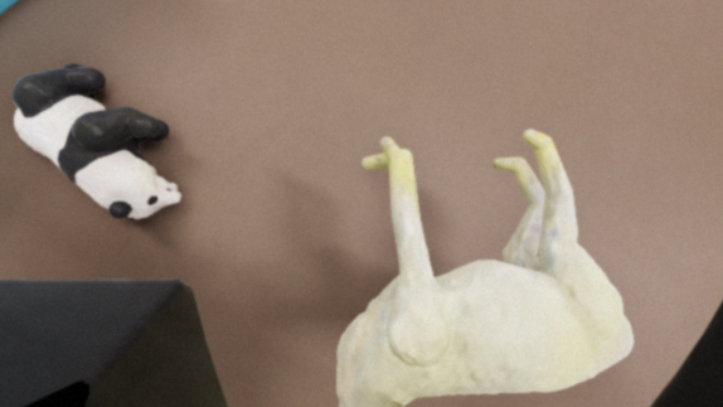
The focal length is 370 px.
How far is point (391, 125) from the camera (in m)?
0.223
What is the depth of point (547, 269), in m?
0.125
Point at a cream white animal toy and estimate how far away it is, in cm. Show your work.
Pixel: (384, 367)
Opposite edges: (358, 315), (623, 309)
Apparent size = √((623 − 358)² + (315 − 309)²) = 265 px
True size ≈ 8.1 cm
Distance = focal length × true size ÷ apparent size = 370 × 8.1 ÷ 265 = 11.3 cm
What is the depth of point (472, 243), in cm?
21.4
